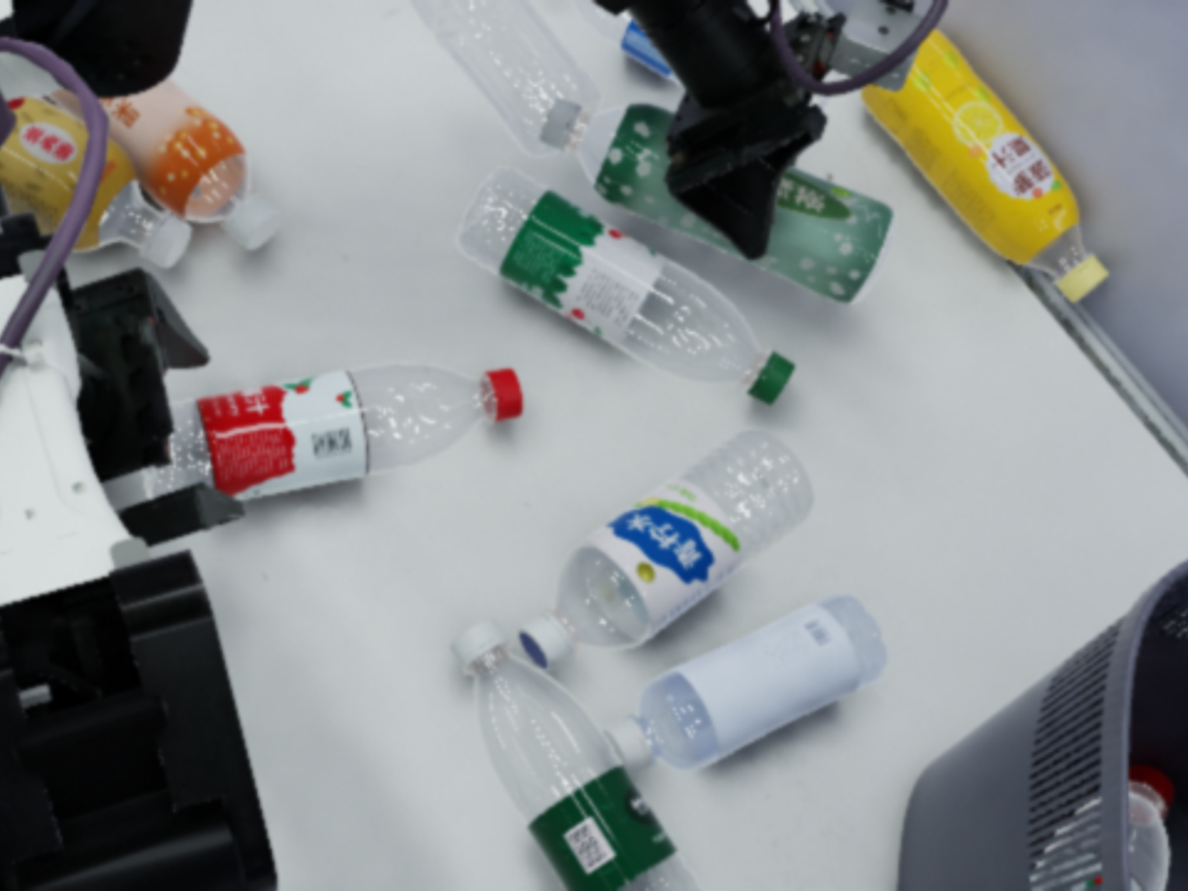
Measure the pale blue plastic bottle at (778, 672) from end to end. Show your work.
True size ≈ 15.6 cm
Edge pixels: (641, 741), (877, 623)
Apparent size = √((877 − 641)² + (741 − 623)²) = 264 px
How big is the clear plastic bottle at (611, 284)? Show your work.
True size ≈ 21.2 cm
Edge pixels: (473, 201), (765, 376)
Apparent size = √((765 − 473)² + (376 − 201)²) = 340 px
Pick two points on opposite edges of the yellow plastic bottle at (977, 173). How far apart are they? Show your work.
True size ≈ 6.7 cm
Edge pixels: (947, 200), (1027, 132)
Apparent size = √((1027 − 947)² + (200 − 132)²) = 105 px
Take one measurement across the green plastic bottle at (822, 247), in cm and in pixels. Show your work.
True size ≈ 6.6 cm
Edge pixels: (805, 289), (847, 188)
Apparent size = √((847 − 805)² + (289 − 188)²) = 109 px
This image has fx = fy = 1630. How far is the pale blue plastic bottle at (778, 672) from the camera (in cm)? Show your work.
Distance from the camera = focal length × true size / apparent size = 1630 × 15.6 / 264 = 96.3 cm
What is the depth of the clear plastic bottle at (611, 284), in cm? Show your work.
Distance from the camera = focal length × true size / apparent size = 1630 × 21.2 / 340 = 101.6 cm
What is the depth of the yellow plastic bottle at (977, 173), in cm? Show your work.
Distance from the camera = focal length × true size / apparent size = 1630 × 6.7 / 105 = 104.0 cm
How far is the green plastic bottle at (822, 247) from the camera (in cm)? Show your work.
Distance from the camera = focal length × true size / apparent size = 1630 × 6.6 / 109 = 98.7 cm
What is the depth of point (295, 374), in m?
1.01
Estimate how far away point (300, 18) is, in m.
1.12
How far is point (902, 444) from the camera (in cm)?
106.2
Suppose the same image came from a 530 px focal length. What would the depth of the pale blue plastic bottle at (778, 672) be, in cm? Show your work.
Distance from the camera = focal length × true size / apparent size = 530 × 15.6 / 264 = 31.3 cm
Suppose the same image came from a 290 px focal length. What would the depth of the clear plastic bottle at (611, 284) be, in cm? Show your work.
Distance from the camera = focal length × true size / apparent size = 290 × 21.2 / 340 = 18.1 cm
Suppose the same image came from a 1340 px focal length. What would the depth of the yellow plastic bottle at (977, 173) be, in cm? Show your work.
Distance from the camera = focal length × true size / apparent size = 1340 × 6.7 / 105 = 85.5 cm
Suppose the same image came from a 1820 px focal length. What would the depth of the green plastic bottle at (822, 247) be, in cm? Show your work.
Distance from the camera = focal length × true size / apparent size = 1820 × 6.6 / 109 = 110.2 cm
